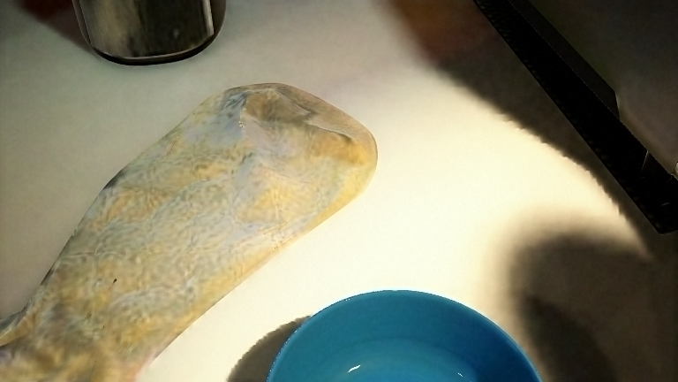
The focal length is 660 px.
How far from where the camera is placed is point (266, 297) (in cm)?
35.2

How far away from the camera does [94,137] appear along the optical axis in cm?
44.2

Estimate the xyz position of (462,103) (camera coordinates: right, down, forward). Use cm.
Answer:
(8.9, -6.3, 47.7)

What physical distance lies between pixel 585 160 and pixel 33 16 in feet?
1.472

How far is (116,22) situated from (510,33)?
309 mm

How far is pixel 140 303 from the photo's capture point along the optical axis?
13.54 inches

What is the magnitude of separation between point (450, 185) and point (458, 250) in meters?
0.054

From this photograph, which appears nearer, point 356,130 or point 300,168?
point 300,168

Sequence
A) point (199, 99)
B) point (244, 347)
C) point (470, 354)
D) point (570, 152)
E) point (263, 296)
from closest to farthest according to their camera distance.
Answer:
point (470, 354) → point (244, 347) → point (263, 296) → point (570, 152) → point (199, 99)

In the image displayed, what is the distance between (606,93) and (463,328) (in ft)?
0.691

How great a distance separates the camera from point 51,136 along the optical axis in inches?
17.38

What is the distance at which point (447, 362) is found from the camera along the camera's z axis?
0.315 metres

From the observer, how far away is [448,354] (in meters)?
0.314

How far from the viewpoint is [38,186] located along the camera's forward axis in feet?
1.338

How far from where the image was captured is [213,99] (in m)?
0.470

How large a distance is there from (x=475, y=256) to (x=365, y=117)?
0.139 metres

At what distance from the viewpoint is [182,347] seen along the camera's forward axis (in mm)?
329

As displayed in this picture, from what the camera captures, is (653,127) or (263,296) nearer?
(263,296)

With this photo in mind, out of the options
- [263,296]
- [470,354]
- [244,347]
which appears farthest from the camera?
[263,296]

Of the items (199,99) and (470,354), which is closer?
(470,354)

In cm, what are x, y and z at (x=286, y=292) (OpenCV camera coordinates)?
(-2.8, 5.4, 35.5)

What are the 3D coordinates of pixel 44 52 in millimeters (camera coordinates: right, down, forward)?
(-228, -107, 512)

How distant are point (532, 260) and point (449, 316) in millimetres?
94
